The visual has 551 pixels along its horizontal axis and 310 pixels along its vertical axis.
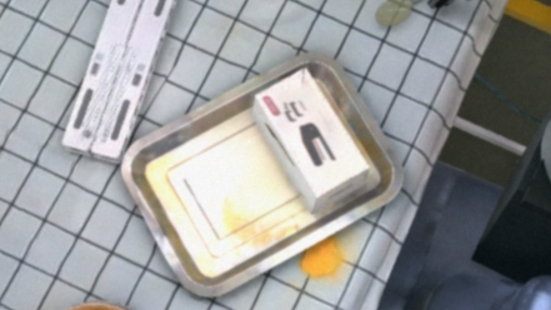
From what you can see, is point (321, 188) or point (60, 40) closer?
point (321, 188)

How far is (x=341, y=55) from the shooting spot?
1.329 meters

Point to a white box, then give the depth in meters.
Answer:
(307, 143), 1.237 meters

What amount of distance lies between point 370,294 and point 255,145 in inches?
7.75

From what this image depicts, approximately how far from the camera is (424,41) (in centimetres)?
133.2

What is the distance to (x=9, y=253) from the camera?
4.142ft

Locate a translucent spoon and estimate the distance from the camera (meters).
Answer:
(384,13), 1.339 meters

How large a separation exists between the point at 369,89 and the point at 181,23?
0.706ft

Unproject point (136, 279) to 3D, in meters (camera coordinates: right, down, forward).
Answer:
(-0.140, 0.126, 1.252)

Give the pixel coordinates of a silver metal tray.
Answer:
(209,213)

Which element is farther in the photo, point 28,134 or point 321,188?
point 28,134

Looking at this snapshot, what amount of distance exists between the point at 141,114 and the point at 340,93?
211mm

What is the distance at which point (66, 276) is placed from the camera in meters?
1.254

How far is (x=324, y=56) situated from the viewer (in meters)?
1.310

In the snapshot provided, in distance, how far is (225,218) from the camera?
50.04 inches

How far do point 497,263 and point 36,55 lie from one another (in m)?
0.632

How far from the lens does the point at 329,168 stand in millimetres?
1228

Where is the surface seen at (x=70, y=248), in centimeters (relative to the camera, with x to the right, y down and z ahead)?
(-20.8, 9.5, 126.3)

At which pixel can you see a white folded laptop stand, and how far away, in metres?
(108, 139), 1.280 metres

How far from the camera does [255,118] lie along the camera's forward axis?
4.254 ft
